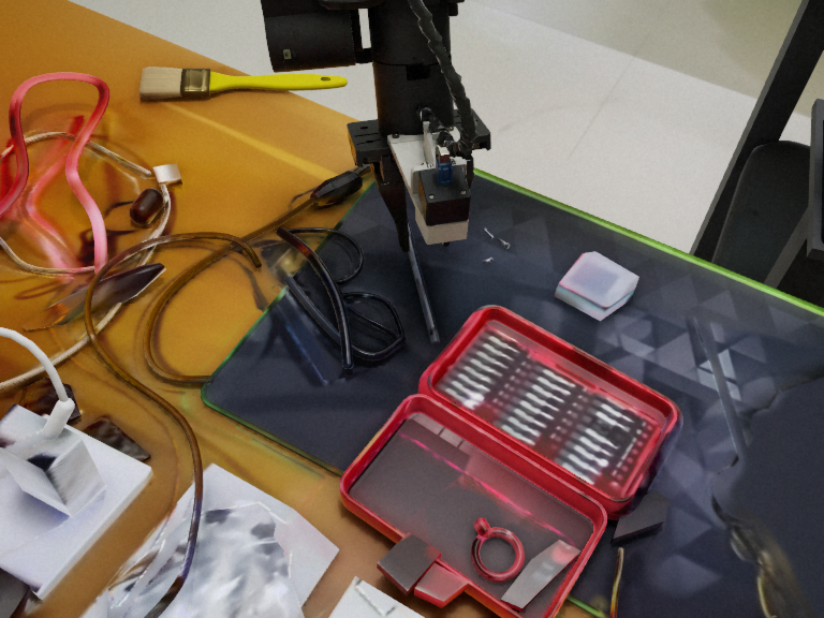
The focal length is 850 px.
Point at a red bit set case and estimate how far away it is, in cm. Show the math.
Pixel: (547, 422)
Edges: (406, 398), (597, 541)
Size in pixels = √((597 − 406)² + (541 − 398)²) = 239 px
Actual size ≈ 16.2 cm
Depth = focal length × actual size / size in pixels = 850 × 16.2 / 239 = 57.6 cm
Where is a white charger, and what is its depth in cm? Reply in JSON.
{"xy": [68, 470], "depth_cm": 51.3}
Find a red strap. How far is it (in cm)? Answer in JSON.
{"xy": [94, 217], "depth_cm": 69.5}
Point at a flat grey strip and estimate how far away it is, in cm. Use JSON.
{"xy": [550, 568], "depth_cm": 54.6}
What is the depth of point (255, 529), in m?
0.56
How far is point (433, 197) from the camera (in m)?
0.55
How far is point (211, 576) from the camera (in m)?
0.54
